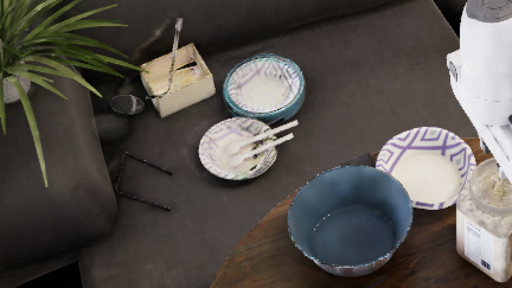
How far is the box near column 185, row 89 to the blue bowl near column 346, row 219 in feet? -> 3.5 ft.
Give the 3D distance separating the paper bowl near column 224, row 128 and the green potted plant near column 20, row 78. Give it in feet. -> 1.5 ft.
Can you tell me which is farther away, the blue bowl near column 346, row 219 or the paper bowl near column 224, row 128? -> The paper bowl.
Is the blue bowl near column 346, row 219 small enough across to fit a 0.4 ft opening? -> No.
